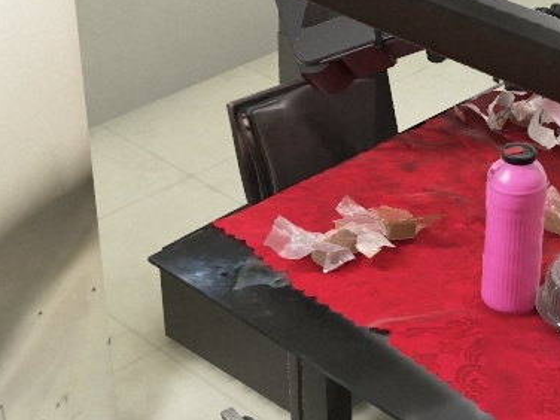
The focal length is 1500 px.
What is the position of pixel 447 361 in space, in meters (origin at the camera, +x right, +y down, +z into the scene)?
(0.278, 0.251, 2.480)

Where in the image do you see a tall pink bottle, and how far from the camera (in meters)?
(520,188), 2.448 meters

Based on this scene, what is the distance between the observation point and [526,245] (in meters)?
2.506

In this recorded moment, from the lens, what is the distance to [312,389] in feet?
9.553

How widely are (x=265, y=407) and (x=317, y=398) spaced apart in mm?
703

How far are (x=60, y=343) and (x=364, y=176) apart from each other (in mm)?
732

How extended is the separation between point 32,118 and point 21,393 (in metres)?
0.622

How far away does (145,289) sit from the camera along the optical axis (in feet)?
13.228

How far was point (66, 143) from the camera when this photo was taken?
2.946m

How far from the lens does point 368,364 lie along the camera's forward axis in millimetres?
2481

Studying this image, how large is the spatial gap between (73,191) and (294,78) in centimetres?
65.2

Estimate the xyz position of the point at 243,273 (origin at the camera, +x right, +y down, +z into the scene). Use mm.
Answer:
(-66, 115, 2720)

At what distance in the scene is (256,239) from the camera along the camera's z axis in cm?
279.7

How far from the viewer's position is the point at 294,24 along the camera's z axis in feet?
9.392

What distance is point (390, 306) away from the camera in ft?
8.591
